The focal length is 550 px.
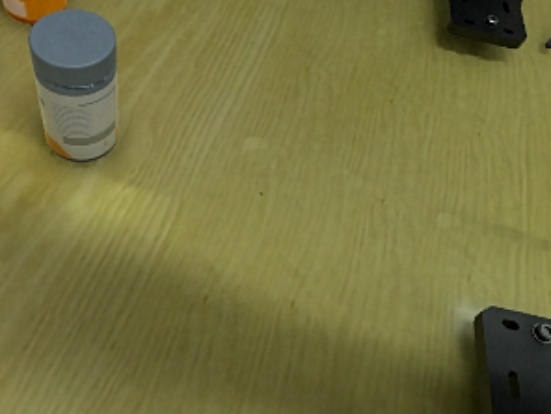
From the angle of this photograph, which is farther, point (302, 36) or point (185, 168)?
point (302, 36)

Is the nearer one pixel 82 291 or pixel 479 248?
pixel 82 291

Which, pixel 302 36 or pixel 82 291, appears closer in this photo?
pixel 82 291

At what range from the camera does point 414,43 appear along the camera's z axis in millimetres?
520

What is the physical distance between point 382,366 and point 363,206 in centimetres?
11.3

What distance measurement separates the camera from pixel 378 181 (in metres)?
0.426

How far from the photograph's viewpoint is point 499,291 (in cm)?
39.9

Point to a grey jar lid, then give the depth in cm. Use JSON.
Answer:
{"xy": [71, 45], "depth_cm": 30.2}

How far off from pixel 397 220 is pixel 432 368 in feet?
0.335

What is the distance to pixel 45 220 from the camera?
34.8cm

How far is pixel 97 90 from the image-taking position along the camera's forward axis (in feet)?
1.048

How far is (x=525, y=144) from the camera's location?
1.575 ft

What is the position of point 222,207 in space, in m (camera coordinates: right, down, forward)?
(-0.037, 0.000, 0.383)

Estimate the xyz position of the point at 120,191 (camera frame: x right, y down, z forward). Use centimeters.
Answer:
(-10.7, -1.1, 37.2)

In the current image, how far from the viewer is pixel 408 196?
424 millimetres

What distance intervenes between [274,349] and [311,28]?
0.974 ft

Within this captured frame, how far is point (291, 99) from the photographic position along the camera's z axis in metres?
0.450

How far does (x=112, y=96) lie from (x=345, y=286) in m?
0.195
